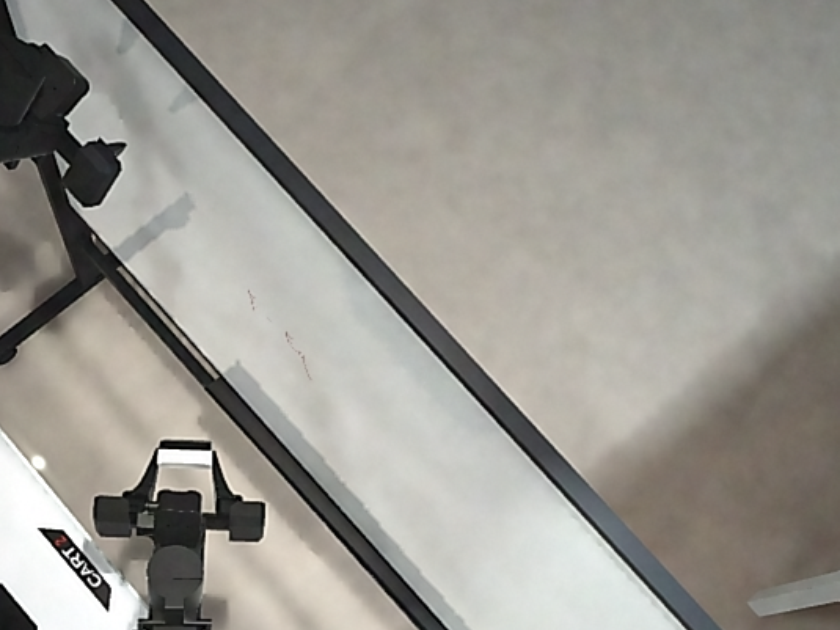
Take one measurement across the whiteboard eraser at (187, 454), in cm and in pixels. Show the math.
True size ≈ 5.8 cm
Opposite edges: (158, 454), (211, 454)
Size in pixels = 211 - 158 = 53 px
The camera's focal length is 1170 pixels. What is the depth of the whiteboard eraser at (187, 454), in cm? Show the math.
Distance = focal length × true size / size in pixels = 1170 × 5.8 / 53 = 128.0 cm
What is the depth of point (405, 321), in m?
1.056
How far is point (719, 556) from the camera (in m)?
2.464
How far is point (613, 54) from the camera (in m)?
2.688
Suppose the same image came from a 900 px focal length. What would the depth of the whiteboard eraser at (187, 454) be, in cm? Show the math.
Distance = focal length × true size / size in pixels = 900 × 5.8 / 53 = 98.5 cm
